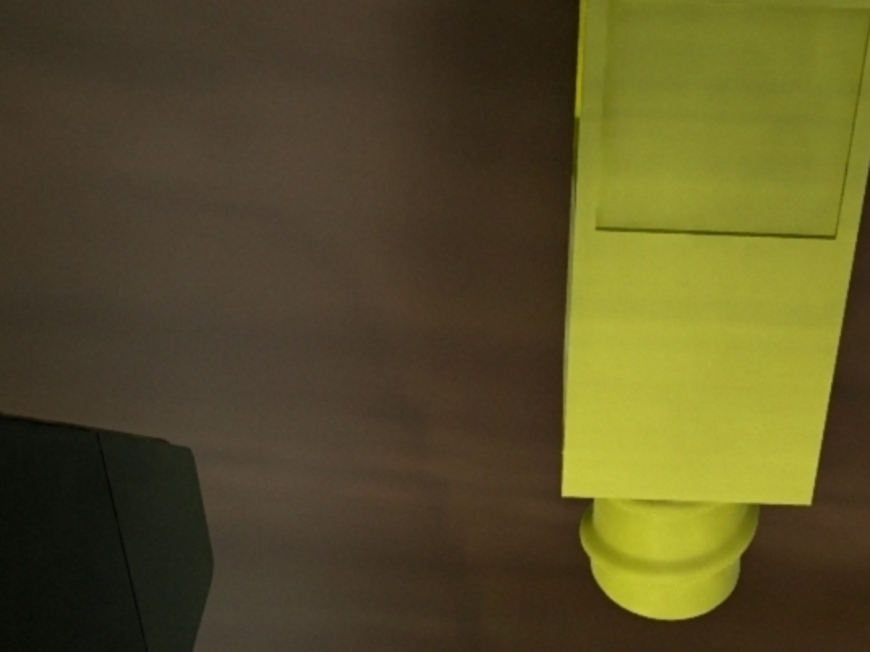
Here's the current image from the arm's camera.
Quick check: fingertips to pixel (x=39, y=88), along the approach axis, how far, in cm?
Still 7.9 centimetres.
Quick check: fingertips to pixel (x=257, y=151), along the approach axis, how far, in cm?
Still 7.9 centimetres.
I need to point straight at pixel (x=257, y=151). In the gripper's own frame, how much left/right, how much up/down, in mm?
Aligning the claw with pixel (x=257, y=151) in the gripper's frame takes 44 millimetres to the left and 19 millimetres down.
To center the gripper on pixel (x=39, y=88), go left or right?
The answer is left.
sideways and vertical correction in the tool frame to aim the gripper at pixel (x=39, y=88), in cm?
The gripper should go 7.0 centimetres to the left and 1.0 centimetres down.
